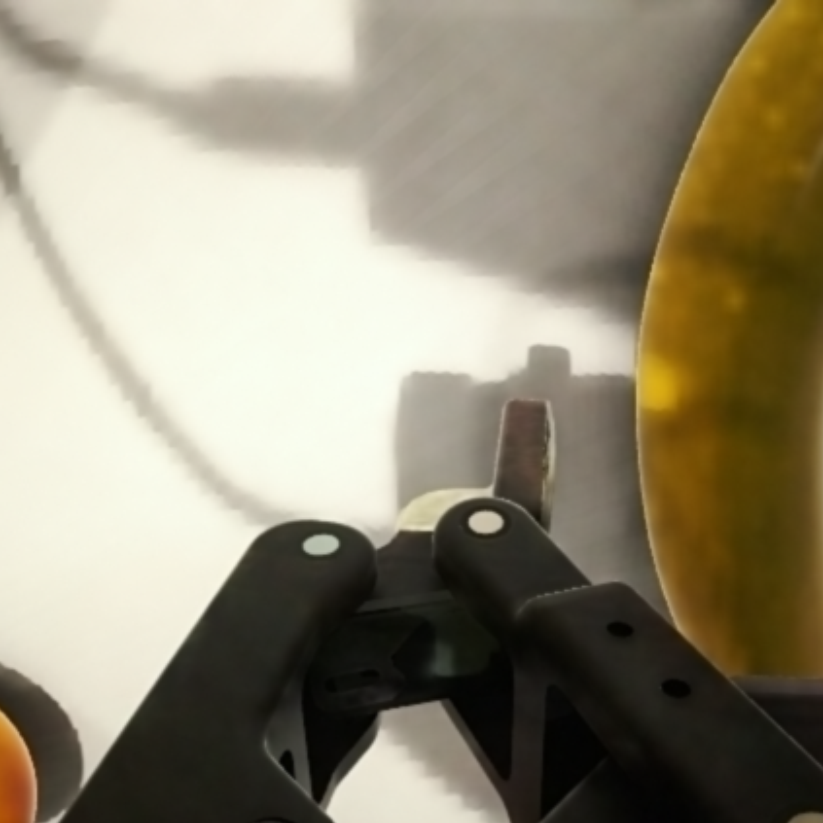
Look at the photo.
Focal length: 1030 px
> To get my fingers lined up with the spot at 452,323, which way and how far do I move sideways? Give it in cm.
Left by 5 cm.
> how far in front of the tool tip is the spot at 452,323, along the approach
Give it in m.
0.04 m.
